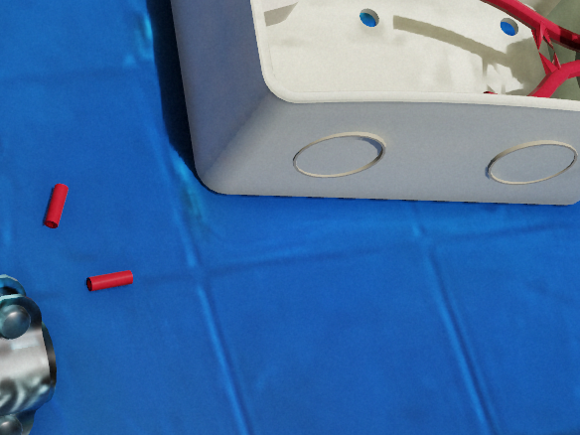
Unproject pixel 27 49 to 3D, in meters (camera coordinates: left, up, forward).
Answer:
(0.058, 0.037, 0.533)

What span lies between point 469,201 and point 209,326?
7.6 cm

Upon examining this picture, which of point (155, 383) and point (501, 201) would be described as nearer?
point (155, 383)

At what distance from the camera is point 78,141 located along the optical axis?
0.527 metres

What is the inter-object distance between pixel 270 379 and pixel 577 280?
85 mm

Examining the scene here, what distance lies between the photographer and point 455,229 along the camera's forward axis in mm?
554

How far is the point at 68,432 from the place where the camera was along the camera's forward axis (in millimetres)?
495

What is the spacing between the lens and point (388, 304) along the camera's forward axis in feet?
1.766

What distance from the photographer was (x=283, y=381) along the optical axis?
1.704ft

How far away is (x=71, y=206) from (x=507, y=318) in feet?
0.342

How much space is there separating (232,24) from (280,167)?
0.112 ft

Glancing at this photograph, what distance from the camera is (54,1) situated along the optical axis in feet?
1.775

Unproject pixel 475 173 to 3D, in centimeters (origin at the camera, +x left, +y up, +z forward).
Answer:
(-4.2, 1.0, 54.5)

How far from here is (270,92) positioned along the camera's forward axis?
497mm

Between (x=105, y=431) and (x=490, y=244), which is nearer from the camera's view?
(x=105, y=431)

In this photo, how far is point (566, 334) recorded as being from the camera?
553mm
